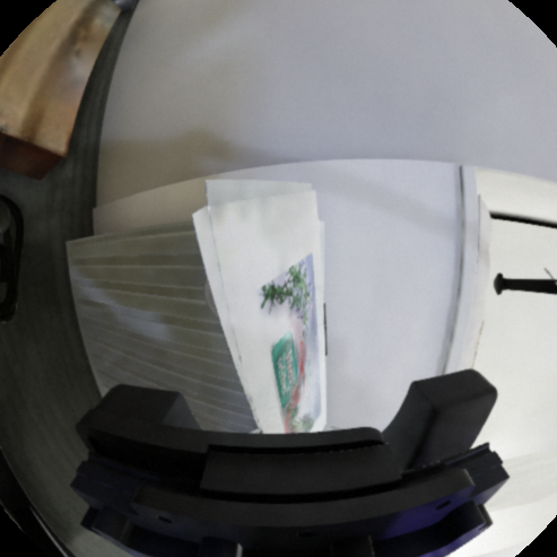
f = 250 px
the white picture card at 261,234 z-depth = 0.15 m
measured depth of the surface at 420,264 = 0.27 m
nearer to lens (the surface at 445,323 / the surface at 304,280) = The surface at 304,280
Distance (the white picture card at 261,234, the surface at 296,218) = 0.05 m
the surface at 394,403 camera distance = 0.31 m
distance to the surface at 220,109 minus distance to the surface at 296,218 = 0.15 m
Distance (the surface at 420,264, the surface at 304,280) = 0.17 m
